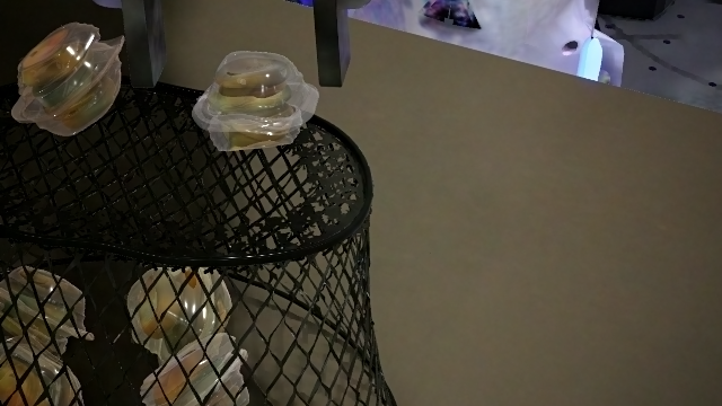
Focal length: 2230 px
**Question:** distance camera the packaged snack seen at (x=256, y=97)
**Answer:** 762 mm.

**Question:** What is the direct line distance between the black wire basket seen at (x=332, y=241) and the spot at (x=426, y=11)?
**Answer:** 478 mm.

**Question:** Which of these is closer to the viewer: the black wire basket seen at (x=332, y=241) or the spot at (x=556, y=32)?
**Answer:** The black wire basket seen at (x=332, y=241).

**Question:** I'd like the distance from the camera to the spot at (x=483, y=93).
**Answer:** 1054 mm.

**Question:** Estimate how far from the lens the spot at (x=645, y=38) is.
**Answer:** 1473 mm.

